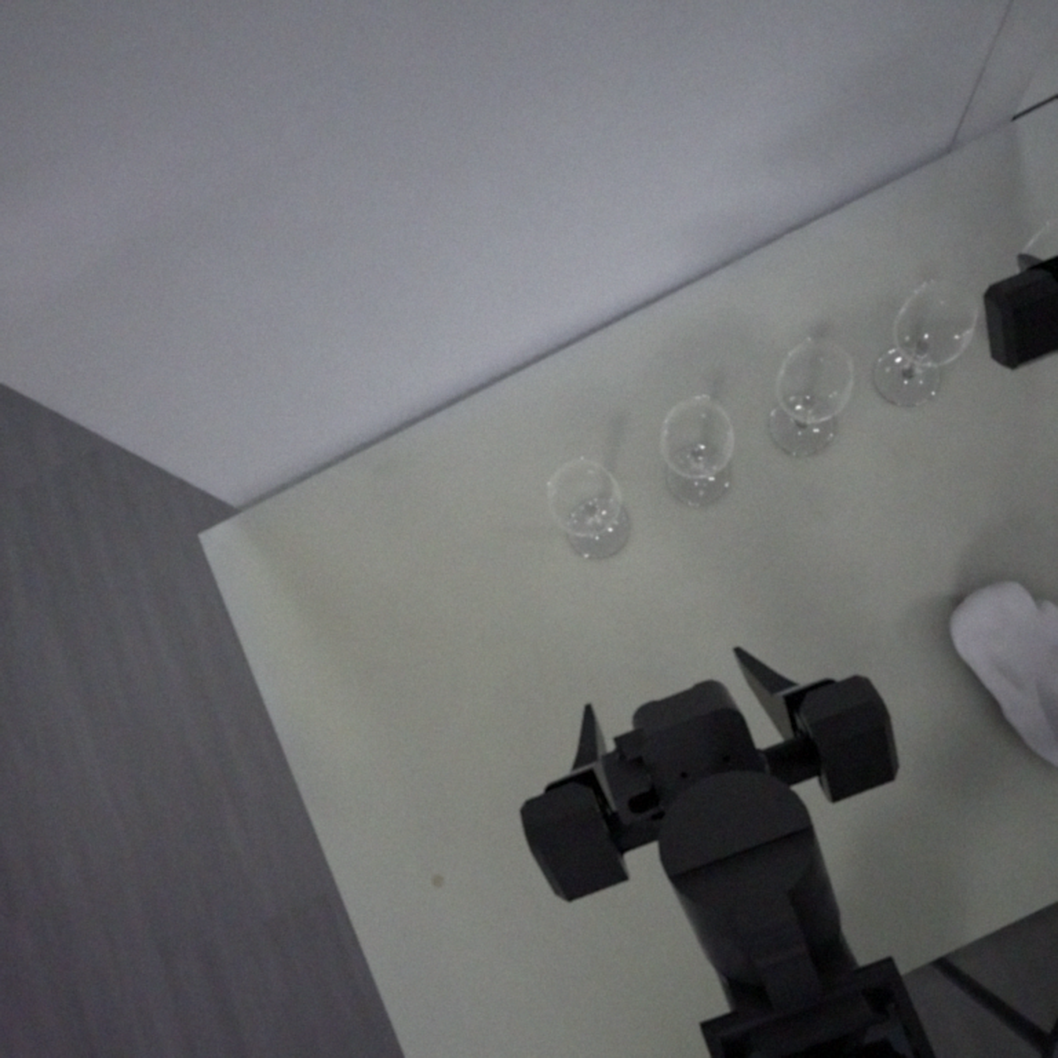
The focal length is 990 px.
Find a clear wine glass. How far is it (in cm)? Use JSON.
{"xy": [823, 374], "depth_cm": 80.0}
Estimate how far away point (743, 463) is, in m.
0.874
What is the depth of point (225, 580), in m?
0.934
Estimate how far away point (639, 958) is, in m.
0.801
